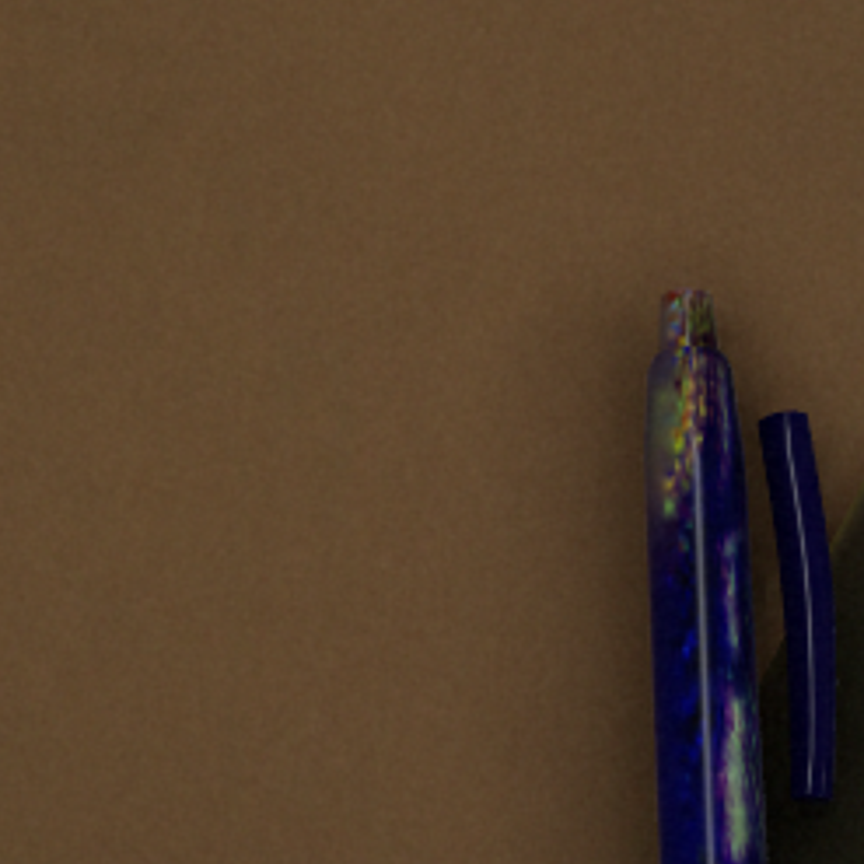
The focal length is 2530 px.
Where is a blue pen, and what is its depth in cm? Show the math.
Pixel: (683, 550)
Edge pixels: (651, 677), (755, 671)
Size in the image = sqrt((755 - 651)^2 + (677 - 671)^2) = 104 px
Actual size: about 1.1 cm
Depth = focal length * actual size / size in the image = 2530 * 1.1 / 104 = 26.8 cm
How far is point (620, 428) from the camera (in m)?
0.281
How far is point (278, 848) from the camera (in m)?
0.266
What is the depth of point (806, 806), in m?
0.264
